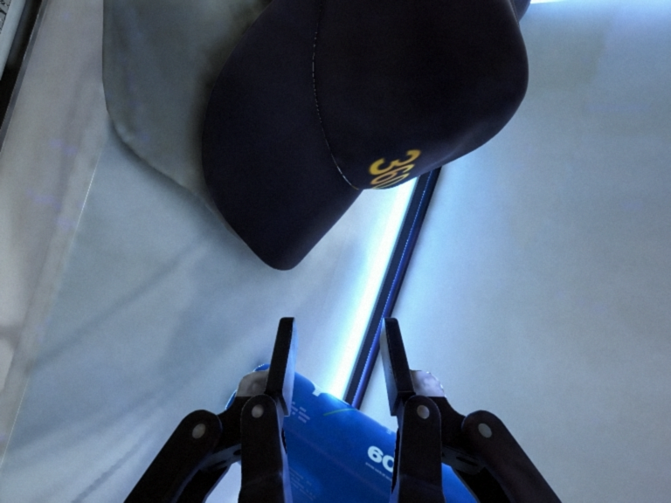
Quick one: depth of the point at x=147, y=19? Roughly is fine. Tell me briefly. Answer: About 8 centimeters.
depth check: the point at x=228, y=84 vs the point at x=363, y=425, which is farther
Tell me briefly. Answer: The point at x=363, y=425.
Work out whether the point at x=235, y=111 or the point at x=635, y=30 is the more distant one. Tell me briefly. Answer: The point at x=635, y=30, by depth.
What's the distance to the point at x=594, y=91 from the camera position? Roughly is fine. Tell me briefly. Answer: The point at x=594, y=91 sits about 39 centimeters away.
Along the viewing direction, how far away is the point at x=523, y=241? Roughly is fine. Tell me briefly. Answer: Estimated at 39 centimeters.
